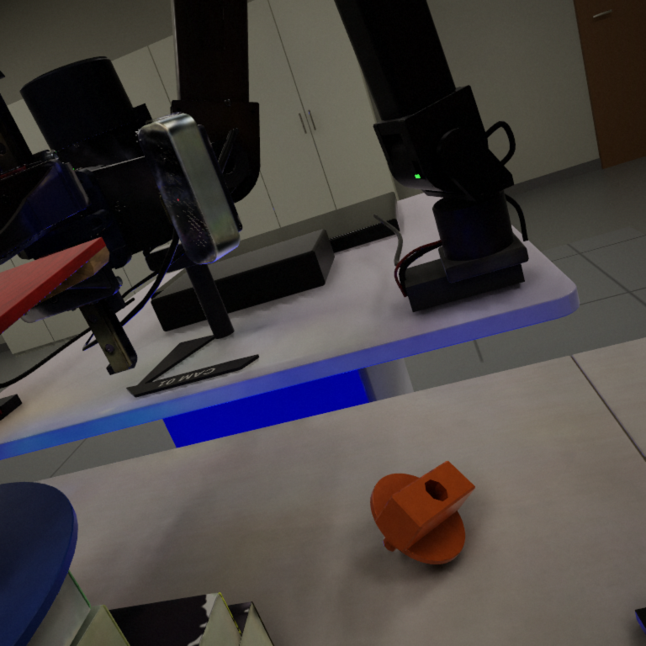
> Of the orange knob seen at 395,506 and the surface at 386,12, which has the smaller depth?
orange knob seen at 395,506
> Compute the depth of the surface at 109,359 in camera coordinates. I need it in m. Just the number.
0.328
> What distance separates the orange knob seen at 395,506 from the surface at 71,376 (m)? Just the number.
0.588
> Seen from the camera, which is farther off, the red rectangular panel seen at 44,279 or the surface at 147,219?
surface at 147,219
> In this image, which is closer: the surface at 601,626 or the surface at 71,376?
surface at 601,626
